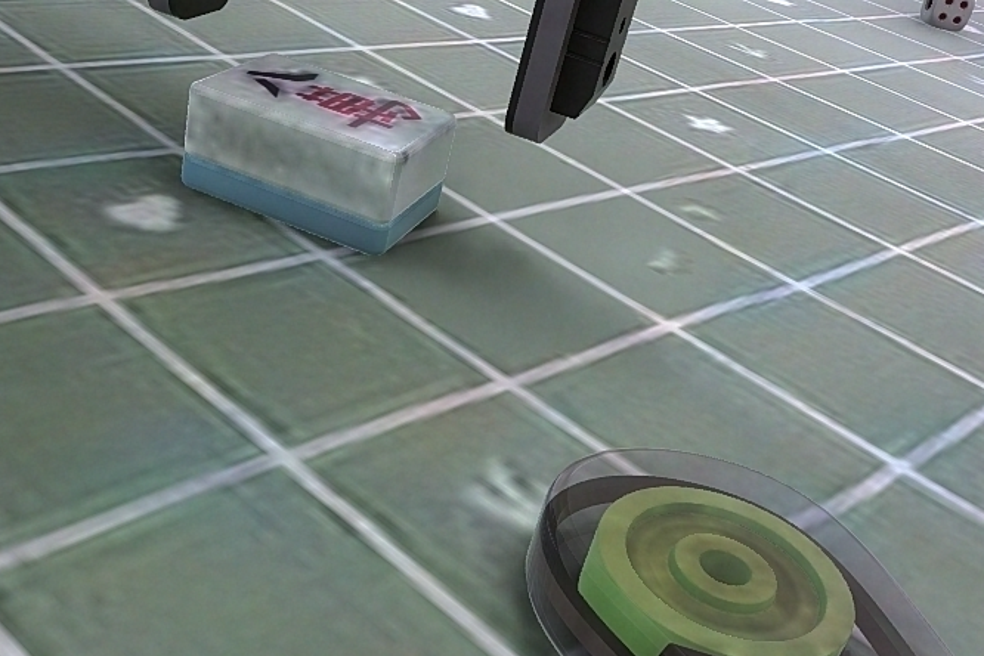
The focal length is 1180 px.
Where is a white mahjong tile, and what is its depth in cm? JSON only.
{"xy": [365, 198], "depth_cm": 21.6}
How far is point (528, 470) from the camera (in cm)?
17.4
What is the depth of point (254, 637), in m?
0.135
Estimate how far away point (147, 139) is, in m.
0.248
